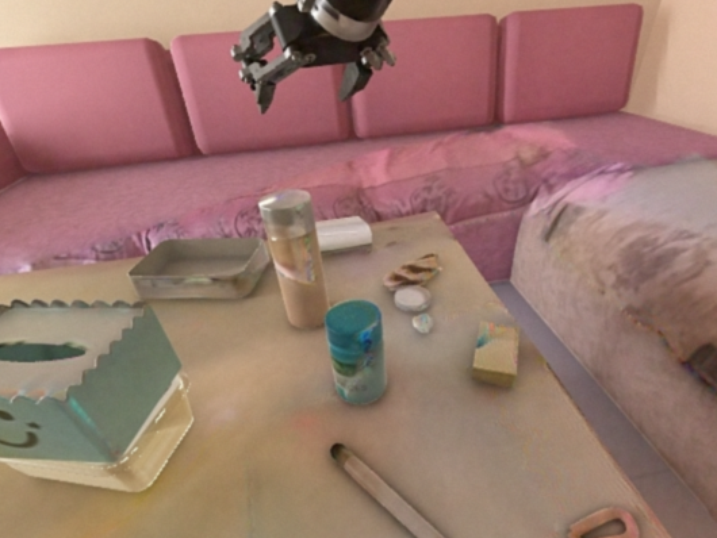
narrower than 80 millimeters, the small yellow block? Return a boolean. true
To pick up the cylindrical container at column 307, row 288, how wide is it across in millimetres? 64 millimeters
Which is at less depth: the teal tissue box at column 71, row 426 or the small yellow block? the teal tissue box
For this image, determine the depth of the grey rectangular container at column 157, row 273. Answer in millimetres. 728 millimeters
